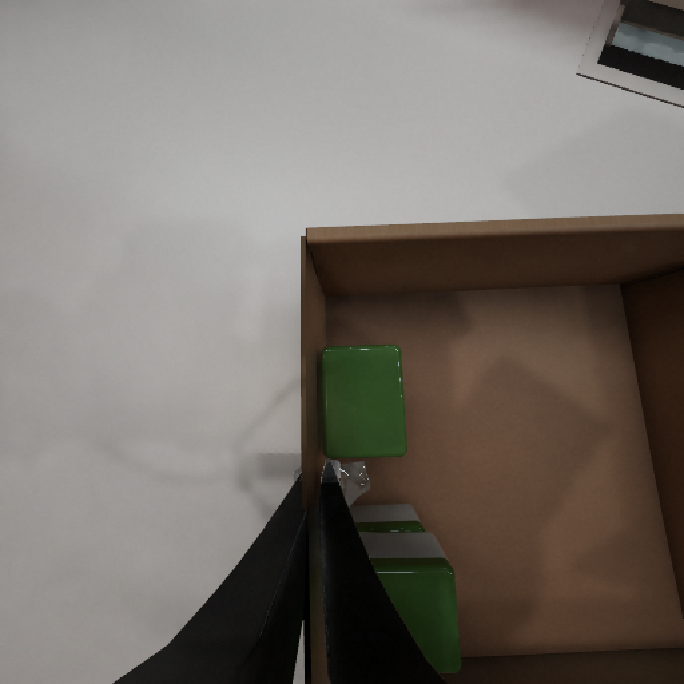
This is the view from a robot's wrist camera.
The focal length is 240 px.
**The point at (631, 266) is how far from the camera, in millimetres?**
I'd say 117 millimeters.

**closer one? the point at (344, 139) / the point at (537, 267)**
That would be the point at (537, 267).

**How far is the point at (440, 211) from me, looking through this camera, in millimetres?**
The depth is 159 millimeters.

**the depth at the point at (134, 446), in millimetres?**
It's 152 millimeters away.

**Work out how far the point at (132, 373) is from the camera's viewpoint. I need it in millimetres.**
The camera is 156 millimeters from the point at (132, 373).

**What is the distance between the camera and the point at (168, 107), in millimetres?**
174 millimeters from the camera.

